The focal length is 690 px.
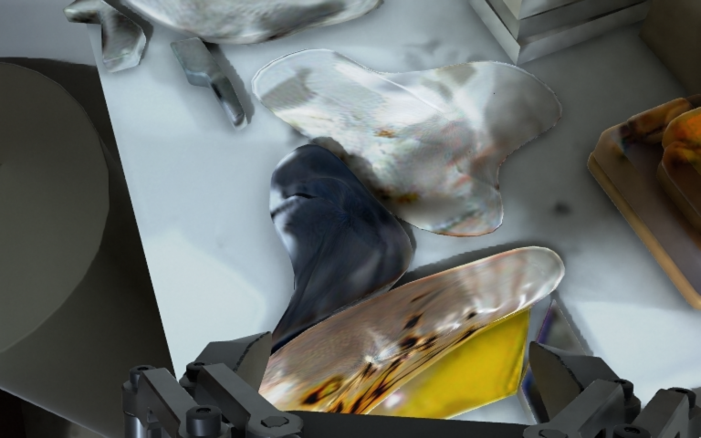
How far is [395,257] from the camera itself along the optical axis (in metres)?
0.380

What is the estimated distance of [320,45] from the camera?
48.4cm

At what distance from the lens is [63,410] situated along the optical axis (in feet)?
2.707

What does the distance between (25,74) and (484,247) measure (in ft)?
2.163

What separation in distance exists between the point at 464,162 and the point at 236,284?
6.10 inches

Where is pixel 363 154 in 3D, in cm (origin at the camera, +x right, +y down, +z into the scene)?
(0.8, -4.0, 42.9)

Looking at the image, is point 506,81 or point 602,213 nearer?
point 602,213

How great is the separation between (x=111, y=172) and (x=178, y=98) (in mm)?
326

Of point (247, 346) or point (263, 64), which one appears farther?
point (263, 64)

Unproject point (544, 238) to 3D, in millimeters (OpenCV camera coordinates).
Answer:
(112, 11, 398)

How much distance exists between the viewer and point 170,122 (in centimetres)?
45.5

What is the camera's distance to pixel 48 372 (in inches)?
28.52

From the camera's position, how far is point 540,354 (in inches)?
8.47

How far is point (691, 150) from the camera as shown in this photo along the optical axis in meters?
0.353

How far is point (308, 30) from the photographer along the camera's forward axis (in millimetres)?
492

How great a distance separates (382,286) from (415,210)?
0.186 feet

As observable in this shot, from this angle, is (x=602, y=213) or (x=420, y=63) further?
(x=420, y=63)

